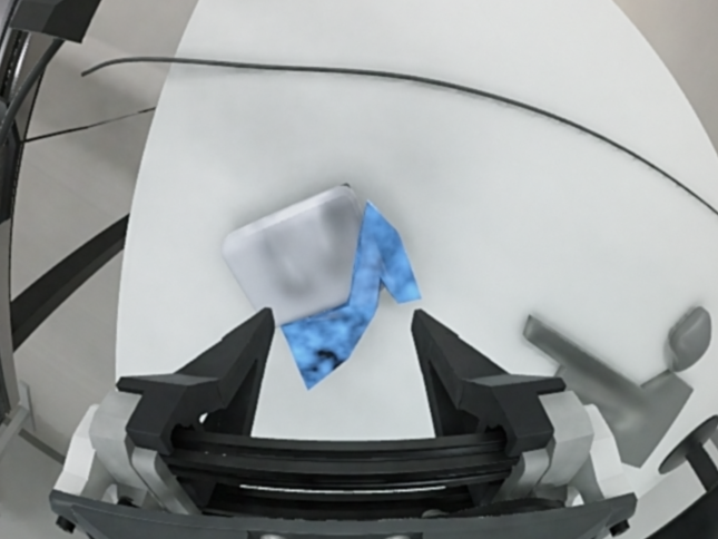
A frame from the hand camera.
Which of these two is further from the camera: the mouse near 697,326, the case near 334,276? the mouse
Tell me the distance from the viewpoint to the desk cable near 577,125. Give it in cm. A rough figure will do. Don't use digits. twenty centimetres
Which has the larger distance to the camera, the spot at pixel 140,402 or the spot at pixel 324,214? the spot at pixel 324,214
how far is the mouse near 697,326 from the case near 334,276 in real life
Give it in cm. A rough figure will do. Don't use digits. forty-two centimetres
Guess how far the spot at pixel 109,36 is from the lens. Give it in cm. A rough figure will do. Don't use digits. sixty-eight centimetres
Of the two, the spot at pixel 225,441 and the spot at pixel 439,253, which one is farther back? the spot at pixel 439,253
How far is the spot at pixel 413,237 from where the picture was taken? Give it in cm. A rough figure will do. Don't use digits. twenty-four centimetres
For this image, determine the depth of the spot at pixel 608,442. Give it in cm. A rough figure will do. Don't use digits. seven centimetres
